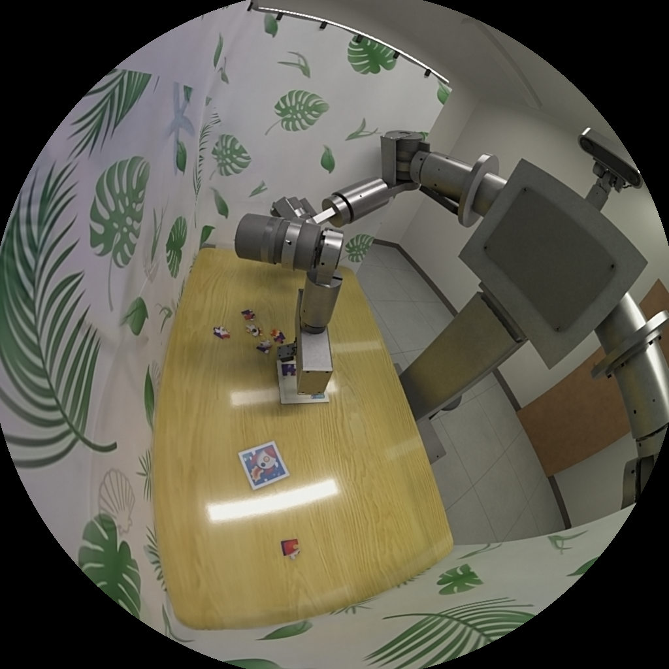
farther from lens, point (284, 464) or point (276, 529) ... Point (284, 464).
real distance point (544, 247) to point (284, 464) ... 64.0 cm.
depth of point (463, 211) ... 44.0 cm.
measured depth of point (393, 582) ... 28.0 cm.
depth to the blue rocket picture card @ (261, 468) ... 38.0 cm.
point (147, 349) range from camera ... 33.3 cm.
